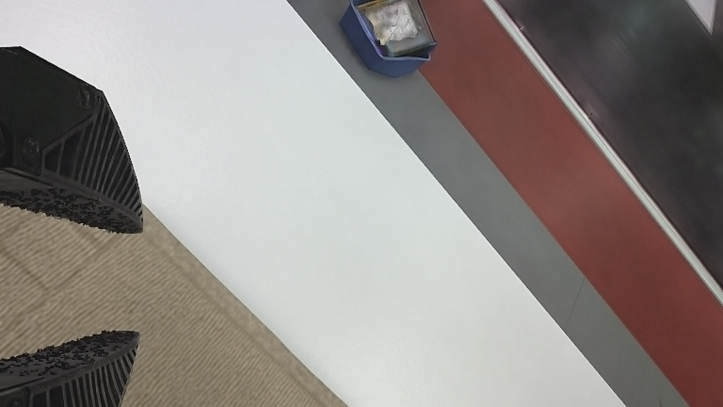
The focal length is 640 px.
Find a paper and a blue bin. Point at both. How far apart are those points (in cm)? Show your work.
Paper: at (401, 22), depth ≈ 197.8 cm
Blue bin: at (404, 66), depth ≈ 200.7 cm
Difference across the image ≈ 13.1 cm
Depth difference = 200.7 − 197.8 = 2.9 cm
Total distance = √(difference across the image² + depth difference²) = √(13.1² + 2.9²) = 13.4 cm
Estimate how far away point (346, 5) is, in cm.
205.9
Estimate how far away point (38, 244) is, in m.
0.271
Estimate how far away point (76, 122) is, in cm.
14.5
